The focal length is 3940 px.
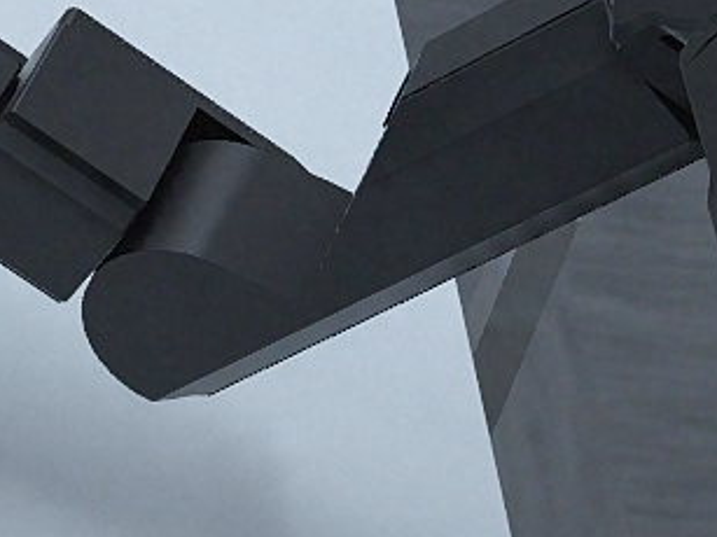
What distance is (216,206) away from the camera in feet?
6.033

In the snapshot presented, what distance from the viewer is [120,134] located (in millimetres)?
1834

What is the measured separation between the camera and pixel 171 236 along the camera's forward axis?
5.978 ft

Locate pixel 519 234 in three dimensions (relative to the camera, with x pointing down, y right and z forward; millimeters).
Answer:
(-15, 72, 1762)

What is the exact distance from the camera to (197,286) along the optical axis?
5.982 ft

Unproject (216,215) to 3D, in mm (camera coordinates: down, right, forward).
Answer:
(-24, -66, 1834)

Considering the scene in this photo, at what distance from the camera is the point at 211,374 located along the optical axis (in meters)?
1.859

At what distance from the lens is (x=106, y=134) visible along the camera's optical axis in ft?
6.001

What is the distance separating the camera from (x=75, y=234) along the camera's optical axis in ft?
5.988

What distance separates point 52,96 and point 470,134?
0.716 ft

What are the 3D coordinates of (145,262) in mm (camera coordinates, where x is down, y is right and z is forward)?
(-3, -98, 1823)

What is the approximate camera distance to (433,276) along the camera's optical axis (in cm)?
179.3

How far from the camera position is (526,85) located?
170.1cm

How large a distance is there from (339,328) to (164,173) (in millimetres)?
116
